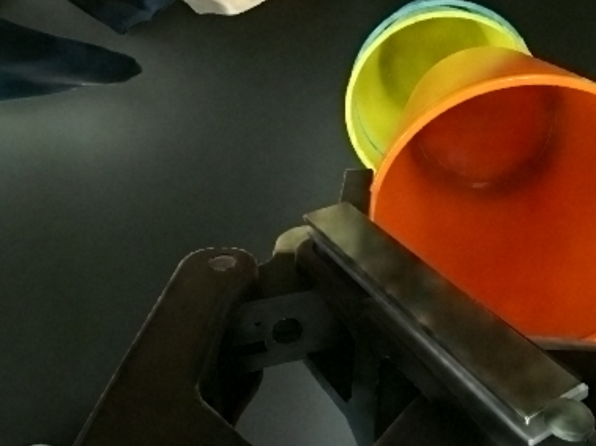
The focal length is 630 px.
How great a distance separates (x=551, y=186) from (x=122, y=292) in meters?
0.302

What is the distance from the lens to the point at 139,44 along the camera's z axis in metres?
0.351

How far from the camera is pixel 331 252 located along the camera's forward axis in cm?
11.0

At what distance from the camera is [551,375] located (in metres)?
0.076

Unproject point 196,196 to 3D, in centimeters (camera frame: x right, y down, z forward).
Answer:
(-6.0, -1.7, 39.1)

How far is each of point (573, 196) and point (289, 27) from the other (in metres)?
0.191

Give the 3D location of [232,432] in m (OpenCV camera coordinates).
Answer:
(-0.008, 0.025, 0.082)

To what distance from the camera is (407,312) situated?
90mm

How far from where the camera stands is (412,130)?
139mm

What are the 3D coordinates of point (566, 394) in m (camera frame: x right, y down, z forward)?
(0.031, 0.020, 0.073)

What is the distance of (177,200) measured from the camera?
394 millimetres

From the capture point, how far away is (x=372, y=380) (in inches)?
3.98

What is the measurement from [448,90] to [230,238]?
27.3 cm

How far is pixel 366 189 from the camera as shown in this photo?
0.485 feet

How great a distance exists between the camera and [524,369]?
77 millimetres
